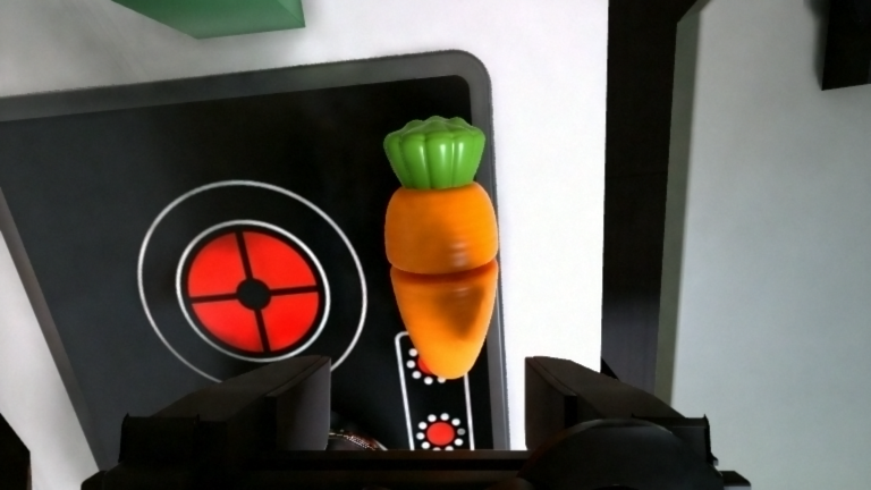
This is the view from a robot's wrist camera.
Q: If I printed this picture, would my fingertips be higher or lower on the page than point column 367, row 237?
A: lower
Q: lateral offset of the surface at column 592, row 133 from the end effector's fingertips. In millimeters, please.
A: right: 61 millimeters
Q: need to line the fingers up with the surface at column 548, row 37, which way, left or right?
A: right
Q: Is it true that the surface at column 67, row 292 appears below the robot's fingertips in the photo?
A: no
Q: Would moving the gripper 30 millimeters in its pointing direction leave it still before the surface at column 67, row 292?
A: yes
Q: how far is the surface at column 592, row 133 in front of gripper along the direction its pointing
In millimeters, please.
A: 34 millimeters
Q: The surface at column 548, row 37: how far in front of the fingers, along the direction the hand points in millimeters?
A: 25 millimeters
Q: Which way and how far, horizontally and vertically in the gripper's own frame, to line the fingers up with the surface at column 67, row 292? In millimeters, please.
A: left: 145 millimeters, then up: 23 millimeters
